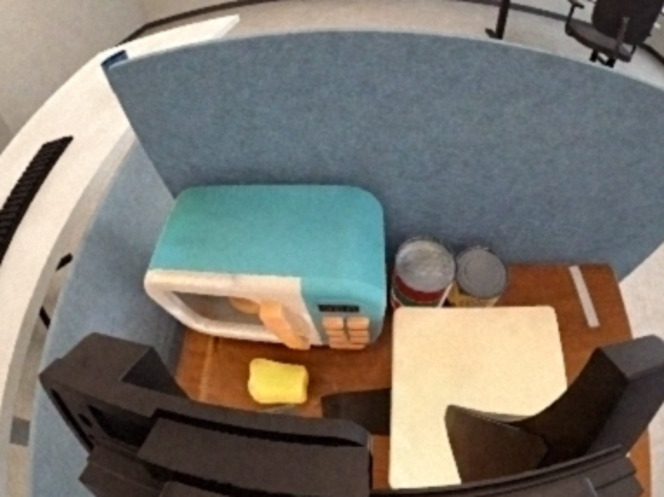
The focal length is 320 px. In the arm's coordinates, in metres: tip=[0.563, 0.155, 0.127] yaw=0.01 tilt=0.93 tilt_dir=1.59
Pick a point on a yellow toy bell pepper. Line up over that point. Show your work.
Yellow toy bell pepper: pixel (290, 387)
Going straight down, the gripper lands at: (372, 423)
Gap right in the image: about -0.079 m
Gap up in the image: about 0.031 m
Image right, in the arm's axes = (cos(yaw), sin(yaw)) = (cos(0.01), sin(0.01)) = (1.000, 0.010)
Image up, in the arm's axes = (-sin(yaw), cos(yaw)) = (-0.010, 1.000)
Move = gap right * image right + gap up * image up = -0.079 * (1.000, 0.010) + 0.031 * (-0.010, 1.000) = (-0.079, 0.030) m
Target = tip + move = (0.563, 0.155) + (-0.079, 0.030) = (0.484, 0.185) m
Length of the move = sqrt((-0.079)^2 + 0.030^2) = 0.085 m
Lined up before the move (within 0.02 m)? 0.085 >= 0.02, so no
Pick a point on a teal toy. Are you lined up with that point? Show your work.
Teal toy: pixel (319, 295)
Going straight down, the gripper lands at: (372, 423)
Gap right in the image: about -0.037 m
Gap up in the image: about 0.083 m
Image right, in the arm's axes = (cos(yaw), sin(yaw)) = (cos(0.01), sin(0.01)) = (1.000, 0.010)
Image up, in the arm's axes = (-sin(yaw), cos(yaw)) = (-0.010, 1.000)
Move = gap right * image right + gap up * image up = -0.037 * (1.000, 0.010) + 0.083 * (-0.010, 1.000) = (-0.038, 0.083) m
Target = tip + move = (0.563, 0.155) + (-0.038, 0.083) = (0.525, 0.238) m
Length of the move = sqrt((-0.038)^2 + 0.083^2) = 0.091 m
Lined up (within 0.02 m)? 0.091 >= 0.02, so no
